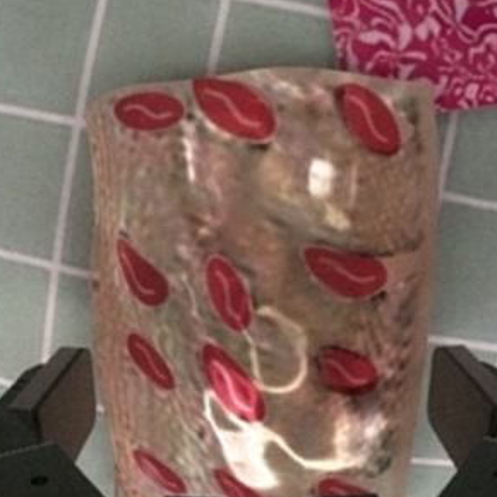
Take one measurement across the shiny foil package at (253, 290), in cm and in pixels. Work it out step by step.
True span ≈ 9.5 cm
Edge pixels: (90, 295), (433, 285)
Span in the image = sqrt((433 - 90)^2 + (295 - 285)^2) = 343 px
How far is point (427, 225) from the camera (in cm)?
14.0
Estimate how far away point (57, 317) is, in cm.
17.6
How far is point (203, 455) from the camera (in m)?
0.14
